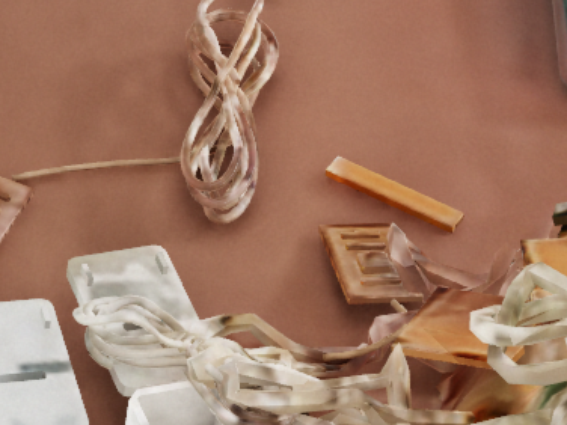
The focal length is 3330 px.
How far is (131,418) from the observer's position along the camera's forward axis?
1.501 ft

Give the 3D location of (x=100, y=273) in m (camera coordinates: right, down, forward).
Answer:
(-0.026, 0.009, 0.475)

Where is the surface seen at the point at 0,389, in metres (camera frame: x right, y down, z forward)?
(-0.039, 0.024, 0.455)

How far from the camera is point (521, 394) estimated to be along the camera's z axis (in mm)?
461

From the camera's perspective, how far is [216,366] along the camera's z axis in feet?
1.51

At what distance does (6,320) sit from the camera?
18.33 inches

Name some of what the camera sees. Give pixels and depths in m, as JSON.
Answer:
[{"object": "brown slotted block", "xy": [353, 267], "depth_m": 0.496}, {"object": "open white case", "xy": [9, 356], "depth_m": 0.460}]

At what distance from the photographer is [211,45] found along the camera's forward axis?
522 mm

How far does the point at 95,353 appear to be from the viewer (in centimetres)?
46.3

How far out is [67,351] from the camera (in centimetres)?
46.3

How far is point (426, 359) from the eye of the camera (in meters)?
0.48
